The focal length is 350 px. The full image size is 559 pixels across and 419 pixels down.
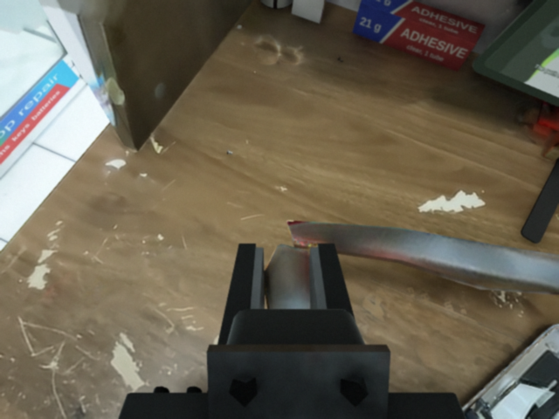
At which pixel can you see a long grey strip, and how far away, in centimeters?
(508, 270), 15.1 centimeters

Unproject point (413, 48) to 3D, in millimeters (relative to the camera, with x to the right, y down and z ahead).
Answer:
(128, -153, 334)

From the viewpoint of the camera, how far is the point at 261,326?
0.204 feet

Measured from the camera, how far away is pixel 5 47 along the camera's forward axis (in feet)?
3.195

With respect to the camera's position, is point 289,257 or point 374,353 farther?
point 289,257

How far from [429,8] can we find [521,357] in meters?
0.296

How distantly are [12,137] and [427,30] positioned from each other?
1250mm

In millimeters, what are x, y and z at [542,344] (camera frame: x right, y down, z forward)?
(168, 86, 223)

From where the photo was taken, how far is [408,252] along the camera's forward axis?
154 mm

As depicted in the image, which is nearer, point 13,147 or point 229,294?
point 229,294

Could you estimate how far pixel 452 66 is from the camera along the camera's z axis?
0.333 m

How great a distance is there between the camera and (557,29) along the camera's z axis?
27.7cm

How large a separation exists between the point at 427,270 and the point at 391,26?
0.264 metres

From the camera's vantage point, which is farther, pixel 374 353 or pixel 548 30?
pixel 548 30

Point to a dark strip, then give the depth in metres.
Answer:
[534,226], 0.266 metres

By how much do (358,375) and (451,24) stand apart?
355 millimetres

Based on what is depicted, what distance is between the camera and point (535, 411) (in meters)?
0.207

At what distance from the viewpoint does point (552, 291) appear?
0.484ft

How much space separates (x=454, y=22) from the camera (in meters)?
0.317
